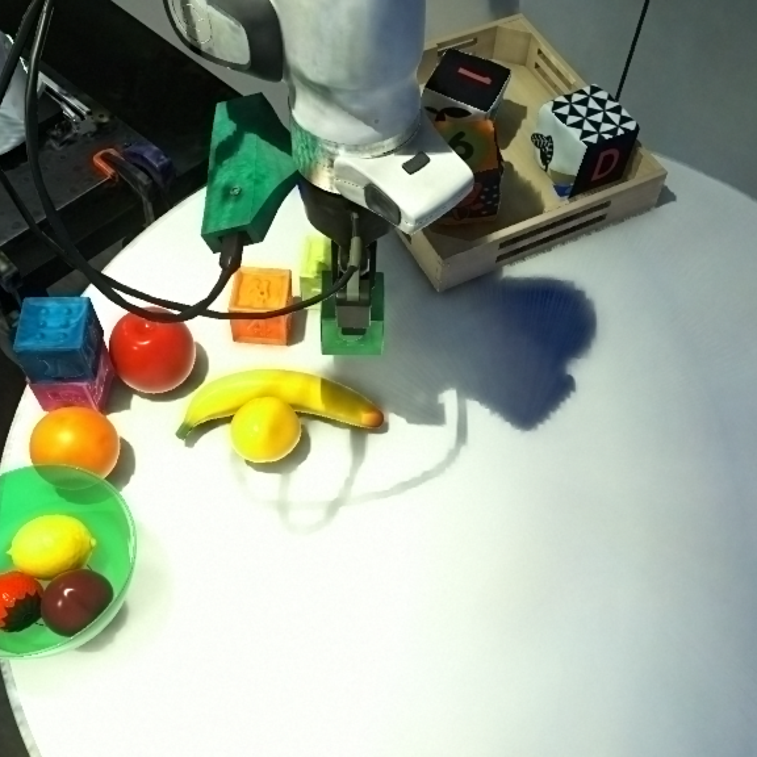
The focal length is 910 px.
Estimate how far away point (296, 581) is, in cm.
75.6
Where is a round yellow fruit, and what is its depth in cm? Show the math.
Position in the image: (270, 435)
Edges: (240, 454), (289, 406)
Apparent size = sqrt((289 - 240)**2 + (454 - 406)**2) = 69 px
Real size ~ 5.9 cm
Depth = focal length * real size / apparent size = 910 * 5.9 / 69 = 77.8 cm
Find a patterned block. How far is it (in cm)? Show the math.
Position in the image: (578, 132)
Edges: (533, 158), (635, 120)
Apparent size = sqrt((635 - 533)**2 + (158 - 120)**2) = 109 px
Real size ~ 11.9 cm
Depth = focal length * real size / apparent size = 910 * 11.9 / 109 = 99.3 cm
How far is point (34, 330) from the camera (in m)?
0.748
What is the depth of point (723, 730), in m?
0.714
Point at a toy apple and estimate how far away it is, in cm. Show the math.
Position in the image: (146, 346)
Edges: (109, 347), (194, 362)
Apparent size = sqrt((194 - 109)**2 + (362 - 347)**2) = 86 px
Real size ~ 7.5 cm
Depth = focal length * real size / apparent size = 910 * 7.5 / 86 = 79.4 cm
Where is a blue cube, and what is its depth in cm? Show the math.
Position in the image: (59, 325)
Edges: (14, 340), (102, 340)
Apparent size = 102 - 14 = 88 px
Real size ~ 7.8 cm
Depth = focal length * real size / apparent size = 910 * 7.8 / 88 = 80.7 cm
